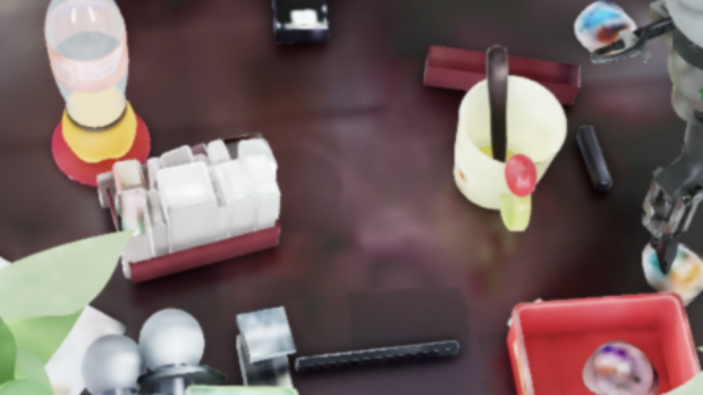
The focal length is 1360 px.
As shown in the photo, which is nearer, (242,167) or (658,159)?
(242,167)

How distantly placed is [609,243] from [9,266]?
2.196ft

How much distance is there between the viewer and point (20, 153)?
124.1 cm

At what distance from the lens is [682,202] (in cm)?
108.6

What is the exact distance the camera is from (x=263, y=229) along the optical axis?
117.9cm

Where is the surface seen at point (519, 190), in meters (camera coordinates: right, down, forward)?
(0.142, -0.006, 1.147)

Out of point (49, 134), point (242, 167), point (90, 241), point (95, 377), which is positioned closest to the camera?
point (90, 241)

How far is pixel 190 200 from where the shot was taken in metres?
1.131

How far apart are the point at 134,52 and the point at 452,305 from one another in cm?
39.4

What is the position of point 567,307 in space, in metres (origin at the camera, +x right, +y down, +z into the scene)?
(0.183, 0.093, 1.152)

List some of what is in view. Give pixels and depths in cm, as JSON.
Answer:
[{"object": "badge", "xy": [627, 365], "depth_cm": 117.6}, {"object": "bottle", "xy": [98, 98], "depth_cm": 114.1}]

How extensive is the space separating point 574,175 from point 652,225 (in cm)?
16.5

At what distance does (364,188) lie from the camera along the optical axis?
125.2 cm

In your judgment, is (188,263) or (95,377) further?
(188,263)

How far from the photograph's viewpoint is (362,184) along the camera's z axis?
125.4 centimetres

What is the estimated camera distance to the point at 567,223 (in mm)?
1251

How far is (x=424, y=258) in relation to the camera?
1.221 m

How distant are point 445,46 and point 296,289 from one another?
0.305 m
